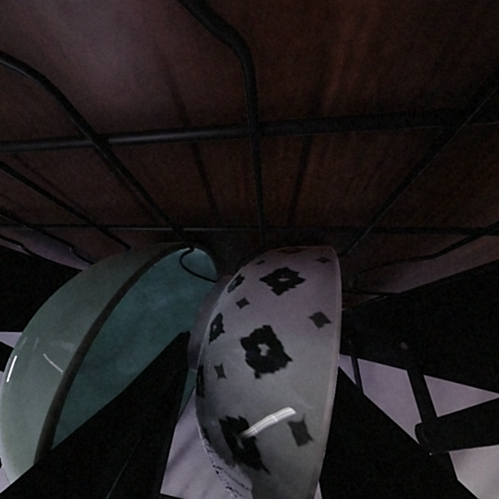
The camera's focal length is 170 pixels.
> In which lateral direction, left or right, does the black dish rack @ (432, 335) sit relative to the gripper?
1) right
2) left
1
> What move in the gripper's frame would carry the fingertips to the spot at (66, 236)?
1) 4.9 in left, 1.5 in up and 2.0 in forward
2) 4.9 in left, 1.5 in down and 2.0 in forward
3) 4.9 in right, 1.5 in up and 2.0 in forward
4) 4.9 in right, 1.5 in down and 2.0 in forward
1
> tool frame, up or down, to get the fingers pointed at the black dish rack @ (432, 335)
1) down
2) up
1
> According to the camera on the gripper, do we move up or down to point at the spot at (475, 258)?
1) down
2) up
2
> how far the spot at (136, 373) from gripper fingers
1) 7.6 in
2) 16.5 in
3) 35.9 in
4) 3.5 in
4
